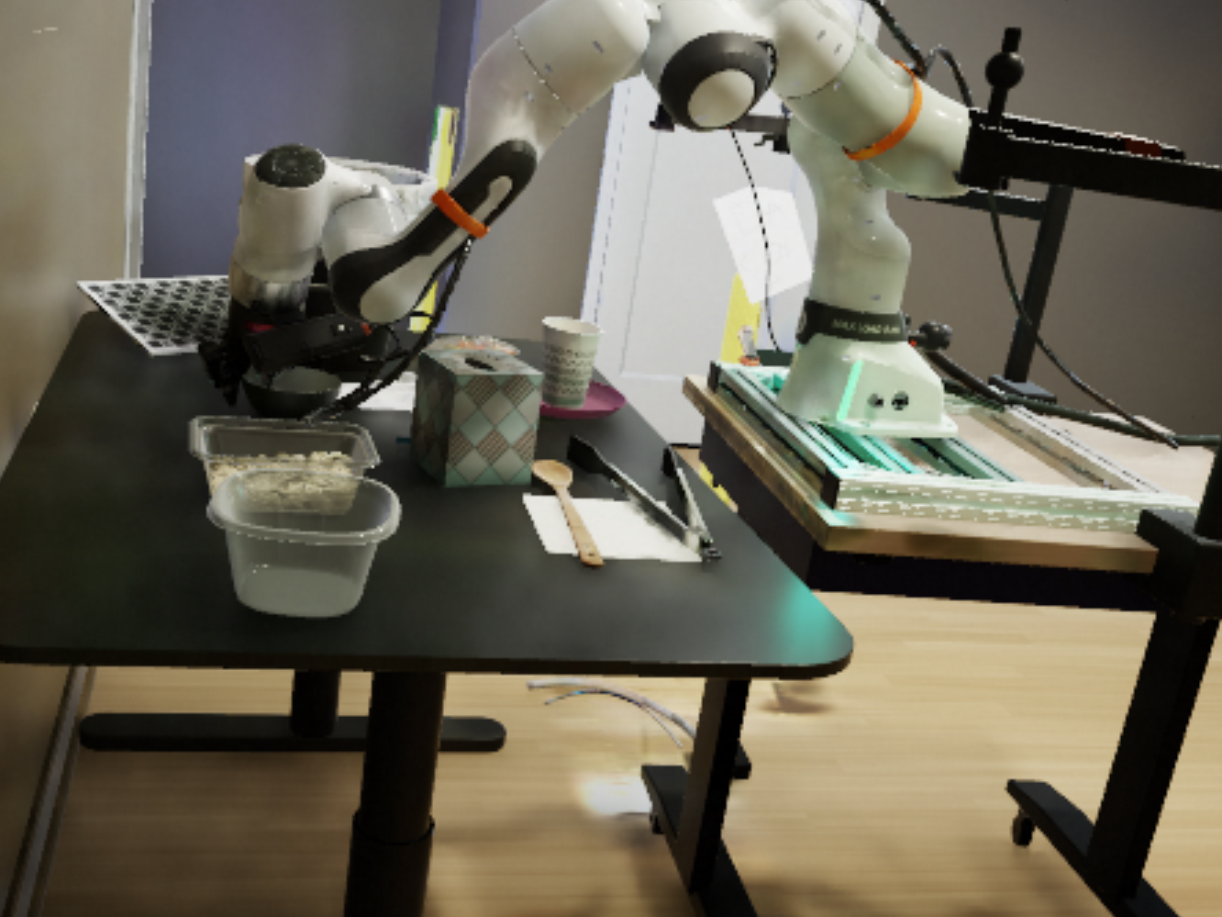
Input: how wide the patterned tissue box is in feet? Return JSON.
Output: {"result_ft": 0.5}
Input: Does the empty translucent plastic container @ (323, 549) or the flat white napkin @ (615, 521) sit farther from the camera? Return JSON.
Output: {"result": "flat white napkin"}
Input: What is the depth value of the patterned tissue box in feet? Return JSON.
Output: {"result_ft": 4.9}
